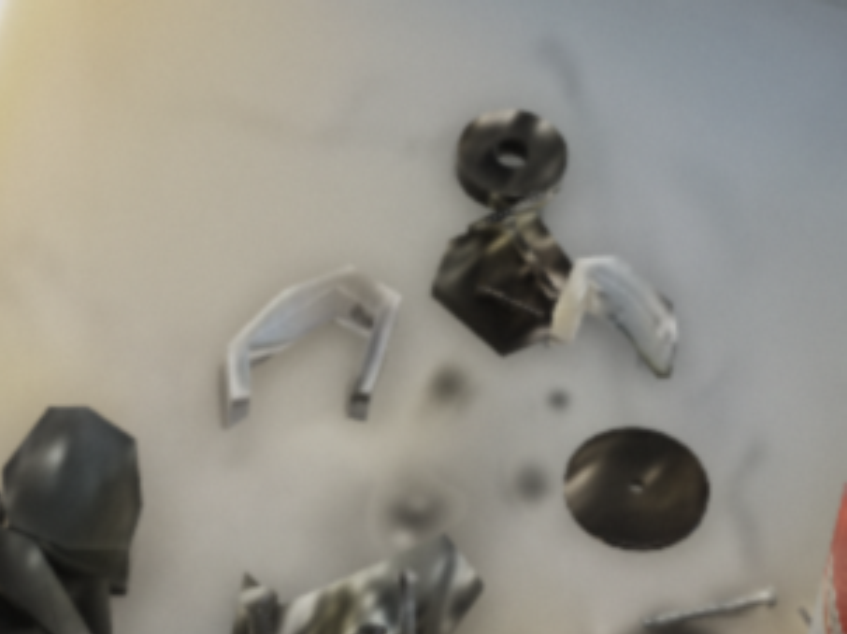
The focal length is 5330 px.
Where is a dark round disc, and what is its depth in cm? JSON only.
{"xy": [632, 450], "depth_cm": 139.4}
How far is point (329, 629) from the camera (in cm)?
135.8
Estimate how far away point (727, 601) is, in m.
1.366
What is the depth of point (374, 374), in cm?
139.2
